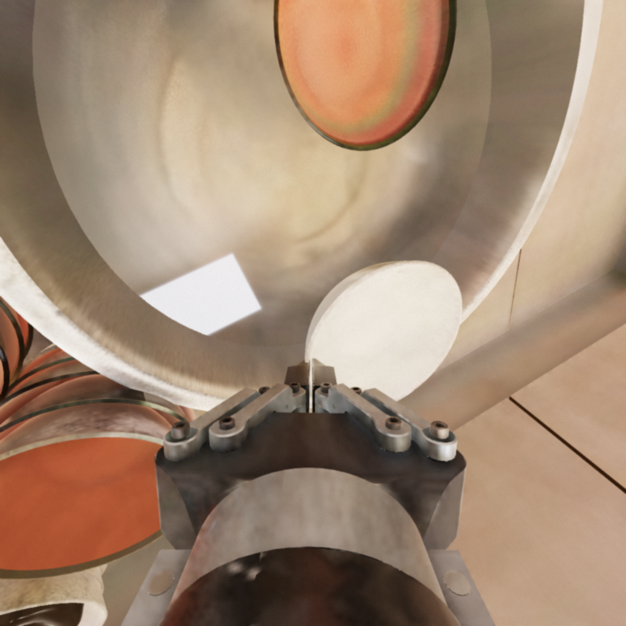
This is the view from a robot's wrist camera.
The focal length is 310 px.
The camera's distance to the spot at pixel <318, 387> comes out to 14.7cm.
The distance from the camera to the spot at pixel <446, 499> is 8.4cm.
Seen from the camera, the spot at pixel <617, 373> lies at a depth of 41.9cm.
